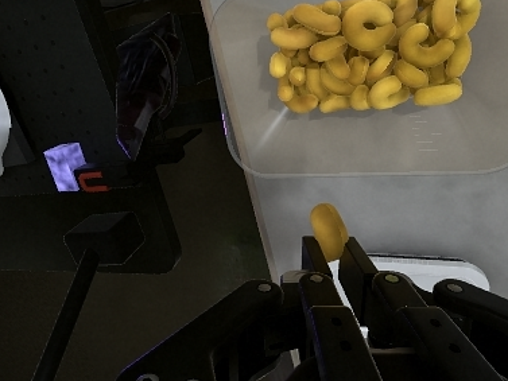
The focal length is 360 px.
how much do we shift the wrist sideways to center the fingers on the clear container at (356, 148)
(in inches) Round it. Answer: right by 1 inch
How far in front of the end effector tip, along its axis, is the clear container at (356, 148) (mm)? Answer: around 69 millimetres
